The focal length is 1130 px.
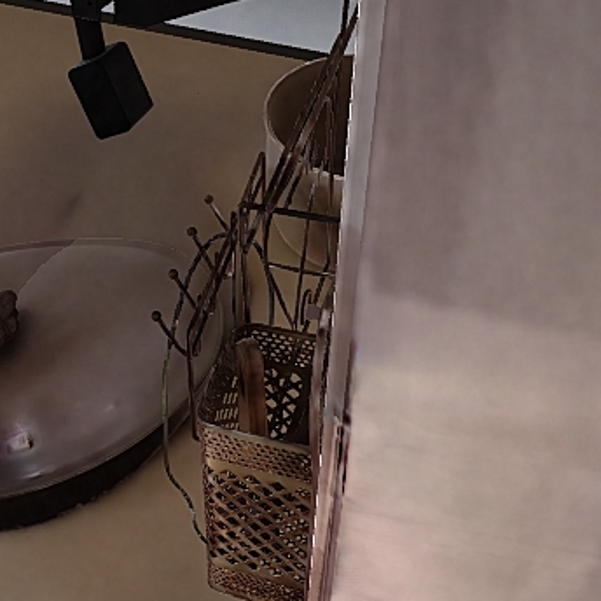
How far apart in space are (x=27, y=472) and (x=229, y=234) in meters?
0.846

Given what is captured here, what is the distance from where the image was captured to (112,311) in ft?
5.113

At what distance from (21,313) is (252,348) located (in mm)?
1040

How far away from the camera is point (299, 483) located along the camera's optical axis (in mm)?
528

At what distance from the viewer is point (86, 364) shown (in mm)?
1493

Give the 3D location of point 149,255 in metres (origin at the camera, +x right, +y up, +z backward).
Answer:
(-0.224, 0.065, -1.691)

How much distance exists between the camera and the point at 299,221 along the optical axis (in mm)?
1707

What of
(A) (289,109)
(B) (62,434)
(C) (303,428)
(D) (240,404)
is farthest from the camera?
(A) (289,109)

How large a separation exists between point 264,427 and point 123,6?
0.729 ft

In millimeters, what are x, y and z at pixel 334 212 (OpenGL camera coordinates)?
(50, 127, -1655)

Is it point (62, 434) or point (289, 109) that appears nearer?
point (62, 434)

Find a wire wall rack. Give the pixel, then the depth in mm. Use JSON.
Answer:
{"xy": [241, 234], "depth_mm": 543}

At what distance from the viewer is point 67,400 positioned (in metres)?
1.462

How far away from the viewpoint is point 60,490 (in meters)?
1.432

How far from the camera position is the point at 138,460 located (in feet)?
4.879

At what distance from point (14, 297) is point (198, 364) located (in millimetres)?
261

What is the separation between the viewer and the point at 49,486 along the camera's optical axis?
1.423 meters

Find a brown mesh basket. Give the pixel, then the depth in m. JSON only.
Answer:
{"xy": [292, 483], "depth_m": 0.530}

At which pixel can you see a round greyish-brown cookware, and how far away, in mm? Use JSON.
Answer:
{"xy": [121, 462], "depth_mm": 1469}
